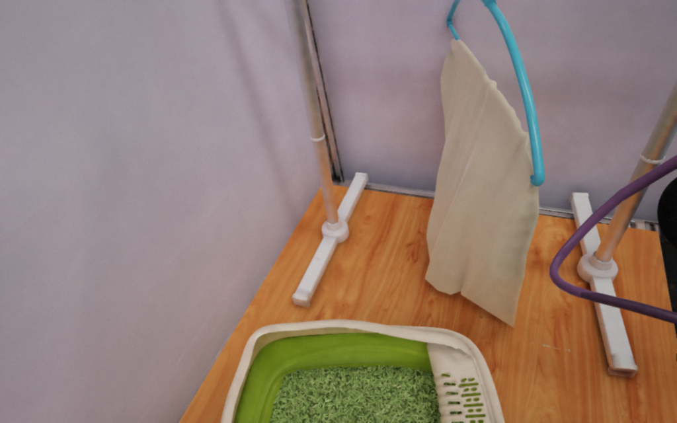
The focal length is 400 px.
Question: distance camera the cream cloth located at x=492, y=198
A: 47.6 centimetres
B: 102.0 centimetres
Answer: A

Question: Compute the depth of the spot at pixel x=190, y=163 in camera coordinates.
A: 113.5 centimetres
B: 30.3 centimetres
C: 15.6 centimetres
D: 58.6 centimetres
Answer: D

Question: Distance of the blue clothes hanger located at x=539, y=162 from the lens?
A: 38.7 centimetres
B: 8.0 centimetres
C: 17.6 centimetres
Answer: A

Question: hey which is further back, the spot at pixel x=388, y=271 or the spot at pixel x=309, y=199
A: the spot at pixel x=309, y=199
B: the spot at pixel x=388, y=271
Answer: A

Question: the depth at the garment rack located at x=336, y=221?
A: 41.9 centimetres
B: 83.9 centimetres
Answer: B

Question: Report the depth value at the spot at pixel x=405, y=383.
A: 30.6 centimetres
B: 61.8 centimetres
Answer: B

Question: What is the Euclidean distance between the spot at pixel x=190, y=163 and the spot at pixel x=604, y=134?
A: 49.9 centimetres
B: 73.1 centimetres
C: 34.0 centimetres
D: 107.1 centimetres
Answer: B

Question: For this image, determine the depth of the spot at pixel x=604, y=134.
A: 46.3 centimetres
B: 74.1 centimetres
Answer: B

